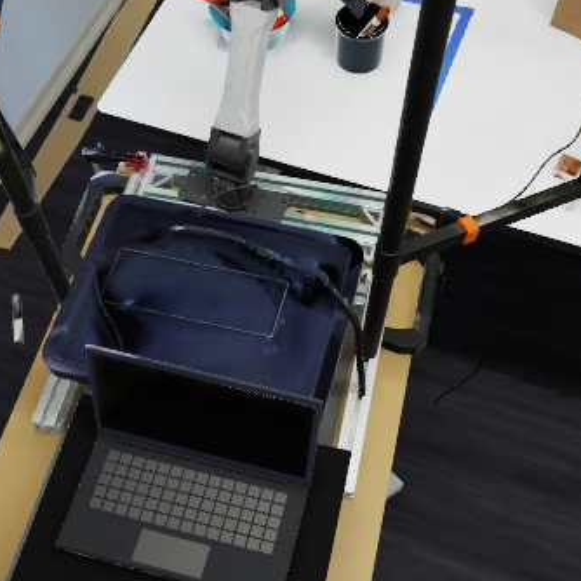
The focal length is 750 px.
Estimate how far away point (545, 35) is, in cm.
154.8
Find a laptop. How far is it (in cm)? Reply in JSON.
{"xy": [169, 463], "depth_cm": 98.9}
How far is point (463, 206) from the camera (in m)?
1.367
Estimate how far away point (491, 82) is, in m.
1.496
